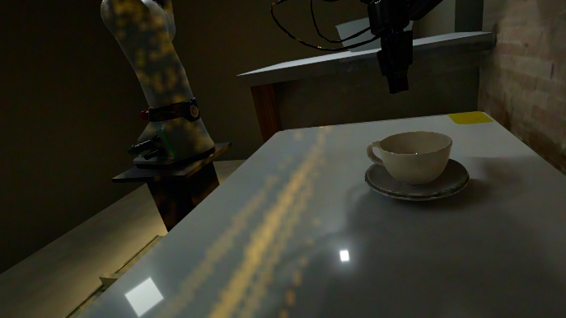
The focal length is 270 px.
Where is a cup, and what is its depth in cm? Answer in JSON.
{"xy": [428, 159], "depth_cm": 37.4}
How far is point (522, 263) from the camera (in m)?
0.274
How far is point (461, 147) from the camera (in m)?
0.550
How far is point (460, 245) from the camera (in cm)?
30.9
